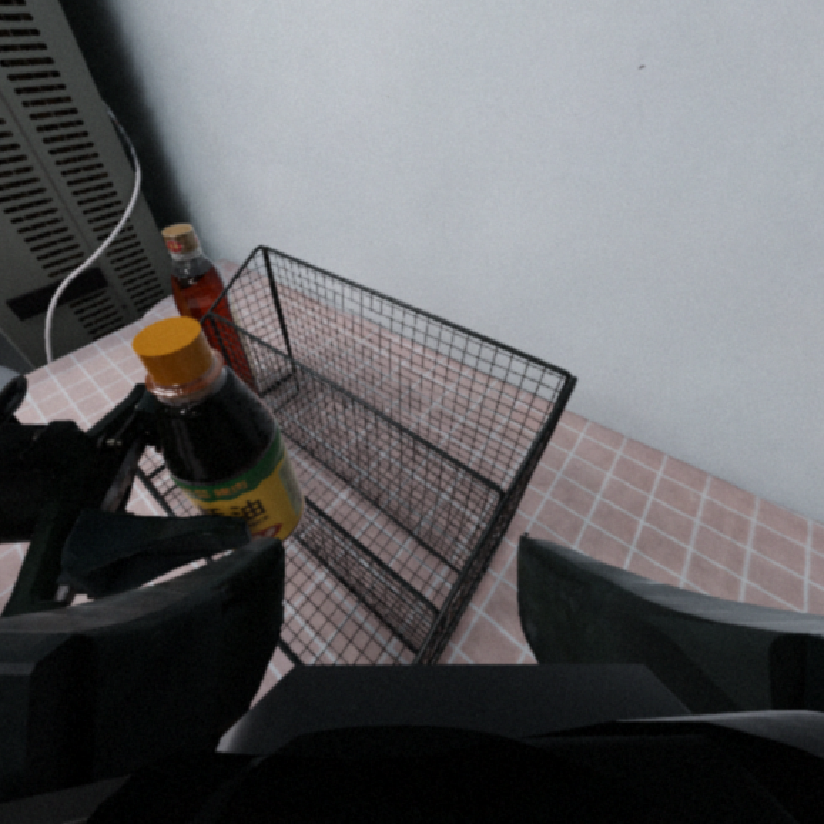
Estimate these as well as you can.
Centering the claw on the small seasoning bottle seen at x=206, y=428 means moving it eight centimetres left and three centimetres up.
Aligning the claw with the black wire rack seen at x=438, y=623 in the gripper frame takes three centimetres right and nine centimetres down.
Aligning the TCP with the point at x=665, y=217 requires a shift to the right.
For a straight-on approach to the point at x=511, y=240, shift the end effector fifteen centimetres right and twenty-three centimetres up.
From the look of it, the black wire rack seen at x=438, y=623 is twenty-three centimetres from the camera.
